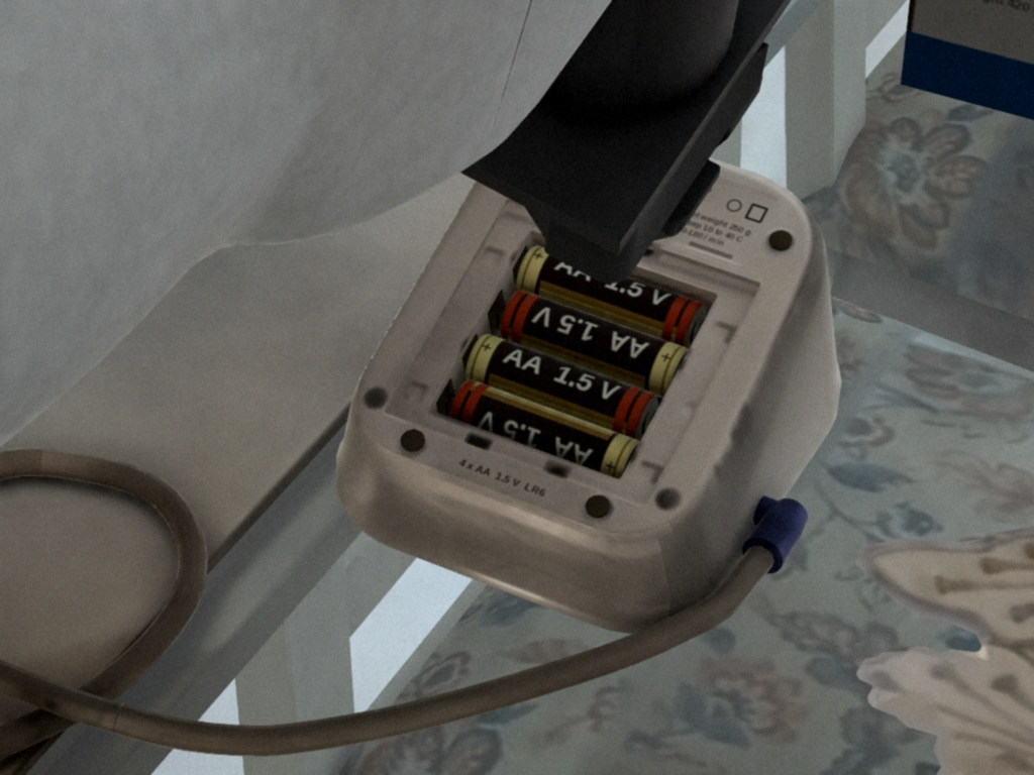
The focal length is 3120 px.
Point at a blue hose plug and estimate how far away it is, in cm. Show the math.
Pixel: (776, 528)
Opposite edges: (755, 526), (797, 542)
Span in pixels = √((797 - 755)² + (542 - 526)²) = 45 px
Actual span ≈ 1.2 cm
Depth = focal length · actual span / span in pixels = 3120 · 1.2 / 45 = 83.2 cm
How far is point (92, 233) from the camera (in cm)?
41.4
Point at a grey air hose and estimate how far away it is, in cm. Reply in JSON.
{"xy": [99, 698], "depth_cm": 73.3}
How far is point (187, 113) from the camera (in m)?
0.43
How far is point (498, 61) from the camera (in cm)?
51.2
